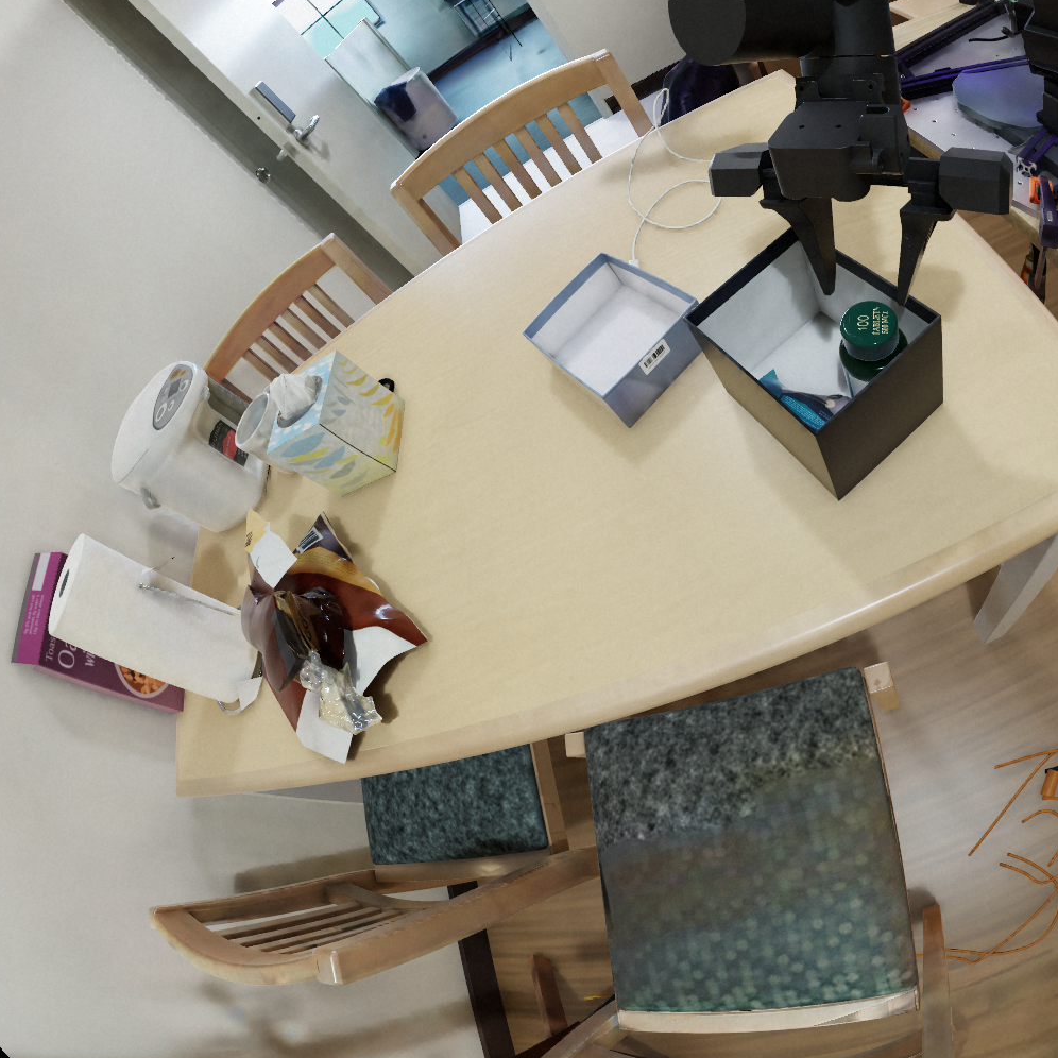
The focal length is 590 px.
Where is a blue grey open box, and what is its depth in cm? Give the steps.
Pixel: (604, 333)
Opposite edges: (574, 382), (667, 282)
Span in the image = sqrt((667 - 574)**2 + (382 - 282)**2) = 137 px
Actual span ~ 13.2 cm
Distance from the camera = focal length * actual span / span in the image = 590 * 13.2 / 137 = 56.8 cm
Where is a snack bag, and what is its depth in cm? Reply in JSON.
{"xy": [299, 636], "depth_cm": 48.8}
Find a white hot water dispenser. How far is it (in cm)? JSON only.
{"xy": [172, 417], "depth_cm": 68.2}
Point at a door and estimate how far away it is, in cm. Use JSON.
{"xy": [229, 58], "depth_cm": 125.2}
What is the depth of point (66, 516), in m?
0.700
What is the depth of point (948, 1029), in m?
0.319
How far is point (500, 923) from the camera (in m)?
1.070
